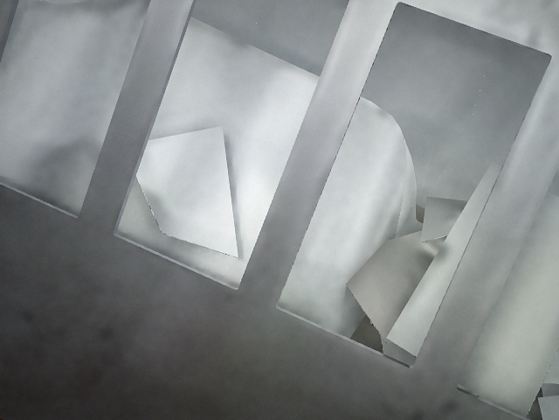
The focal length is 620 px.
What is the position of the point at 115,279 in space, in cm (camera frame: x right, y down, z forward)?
(-4.2, 1.8, 15.8)

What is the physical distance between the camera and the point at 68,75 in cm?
22.1

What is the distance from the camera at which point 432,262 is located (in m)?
0.194

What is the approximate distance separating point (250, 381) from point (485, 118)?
16.2 cm

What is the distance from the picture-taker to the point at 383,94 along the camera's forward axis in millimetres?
278

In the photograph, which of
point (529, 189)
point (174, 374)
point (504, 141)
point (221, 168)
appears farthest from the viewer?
point (504, 141)

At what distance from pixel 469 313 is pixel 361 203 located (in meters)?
0.063

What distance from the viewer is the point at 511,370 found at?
164 mm

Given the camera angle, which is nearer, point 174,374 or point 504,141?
point 174,374

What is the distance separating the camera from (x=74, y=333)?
16.2cm

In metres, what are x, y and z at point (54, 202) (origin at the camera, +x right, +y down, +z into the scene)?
(-0.074, -0.002, 0.204)

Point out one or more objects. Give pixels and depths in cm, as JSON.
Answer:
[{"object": "white polygonal slab", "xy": [201, 179], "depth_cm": 18.9}]

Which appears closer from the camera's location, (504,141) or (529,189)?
(529,189)

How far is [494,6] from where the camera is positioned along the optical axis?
134mm

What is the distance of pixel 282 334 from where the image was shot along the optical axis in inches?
5.93

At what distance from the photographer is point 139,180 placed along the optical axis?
19.2 centimetres

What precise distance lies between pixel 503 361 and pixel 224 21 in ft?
0.690

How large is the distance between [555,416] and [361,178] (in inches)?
4.44
